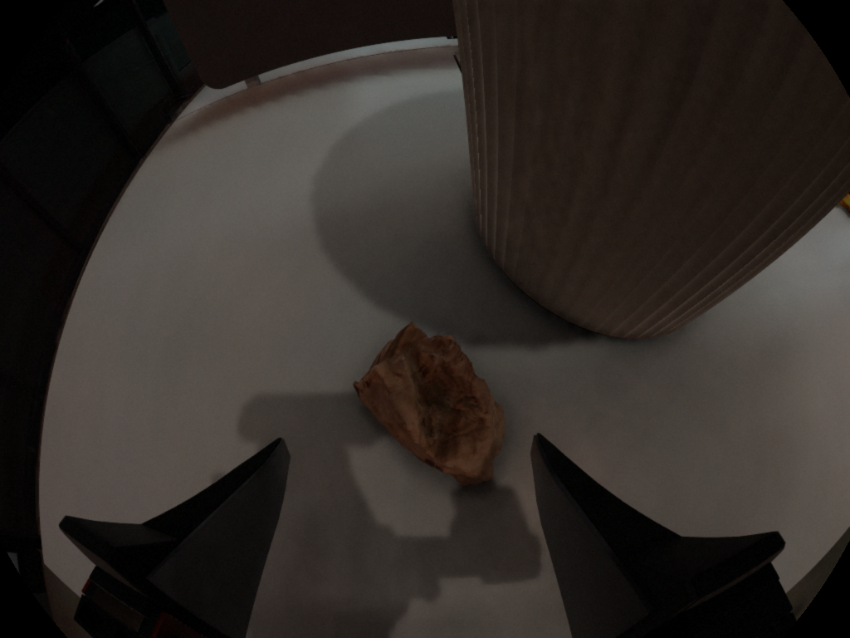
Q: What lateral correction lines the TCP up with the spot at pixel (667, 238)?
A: right 8.7 centimetres
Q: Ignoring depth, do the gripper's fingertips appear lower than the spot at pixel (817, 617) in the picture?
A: no
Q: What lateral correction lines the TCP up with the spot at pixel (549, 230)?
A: right 5.6 centimetres
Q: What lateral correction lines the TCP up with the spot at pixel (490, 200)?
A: right 3.6 centimetres
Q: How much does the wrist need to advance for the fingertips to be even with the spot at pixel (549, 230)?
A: around 5.0 centimetres
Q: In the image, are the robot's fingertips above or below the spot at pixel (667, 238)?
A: below
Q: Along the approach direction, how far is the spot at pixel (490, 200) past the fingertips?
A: around 8.4 centimetres
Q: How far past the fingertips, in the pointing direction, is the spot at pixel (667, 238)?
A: around 1.2 centimetres
